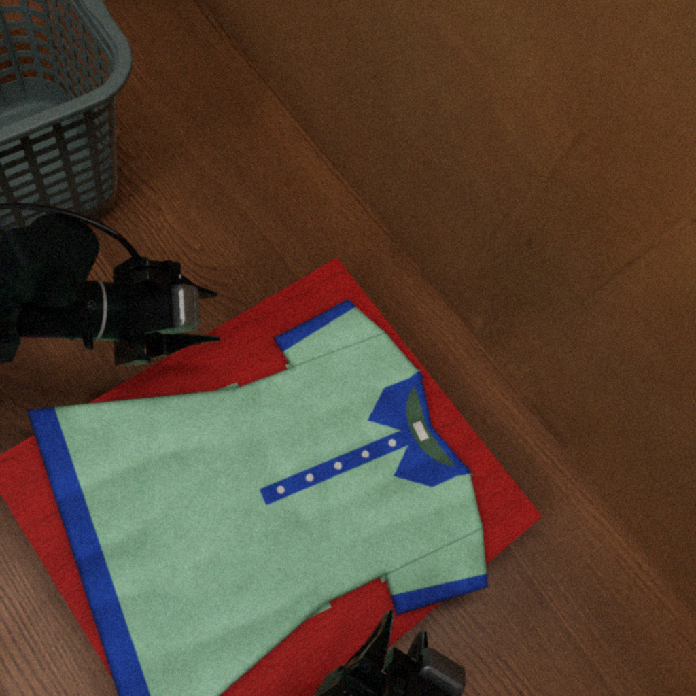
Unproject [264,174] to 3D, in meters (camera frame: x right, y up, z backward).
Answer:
(-0.126, 0.261, -1.081)

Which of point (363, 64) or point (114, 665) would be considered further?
point (363, 64)

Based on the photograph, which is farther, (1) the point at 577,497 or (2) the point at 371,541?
(1) the point at 577,497

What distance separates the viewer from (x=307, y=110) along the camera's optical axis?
1092 mm

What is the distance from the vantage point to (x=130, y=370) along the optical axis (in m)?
0.93

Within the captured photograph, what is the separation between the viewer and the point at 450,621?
34.65 inches

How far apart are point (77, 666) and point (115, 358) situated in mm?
353

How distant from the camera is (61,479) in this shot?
2.550ft

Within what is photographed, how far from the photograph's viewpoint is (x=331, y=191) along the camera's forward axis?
1.09m

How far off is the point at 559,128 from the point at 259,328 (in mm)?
412

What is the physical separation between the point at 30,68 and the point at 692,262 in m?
0.89

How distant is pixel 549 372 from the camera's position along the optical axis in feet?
3.04

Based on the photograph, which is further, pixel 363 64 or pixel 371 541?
pixel 363 64

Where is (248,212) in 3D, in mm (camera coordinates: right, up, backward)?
(-145, 198, -1051)

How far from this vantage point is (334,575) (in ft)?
2.58

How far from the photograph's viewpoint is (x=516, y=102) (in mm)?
731

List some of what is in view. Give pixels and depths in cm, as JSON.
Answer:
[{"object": "shirt", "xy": [295, 462], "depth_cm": 82.8}, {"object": "grey plastic basket", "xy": [31, 164], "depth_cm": 80.8}, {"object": "board", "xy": [499, 513], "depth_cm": 85.1}]

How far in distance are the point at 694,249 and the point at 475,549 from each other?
402 millimetres
